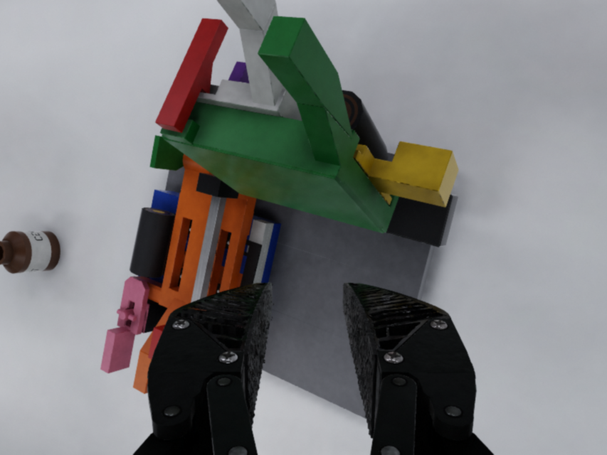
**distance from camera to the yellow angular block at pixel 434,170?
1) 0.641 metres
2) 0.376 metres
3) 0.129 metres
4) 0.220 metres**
4) 0.220 metres

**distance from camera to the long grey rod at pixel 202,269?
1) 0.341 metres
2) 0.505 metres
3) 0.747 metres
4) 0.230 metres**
1) 0.341 metres

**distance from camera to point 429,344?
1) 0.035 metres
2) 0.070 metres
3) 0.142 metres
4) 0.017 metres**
3) 0.142 metres

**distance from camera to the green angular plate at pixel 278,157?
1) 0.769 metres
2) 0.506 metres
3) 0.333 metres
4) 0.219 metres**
4) 0.219 metres

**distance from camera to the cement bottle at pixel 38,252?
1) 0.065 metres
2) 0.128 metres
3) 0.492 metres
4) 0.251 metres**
3) 0.492 metres

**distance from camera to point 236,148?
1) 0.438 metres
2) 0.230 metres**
2) 0.230 metres

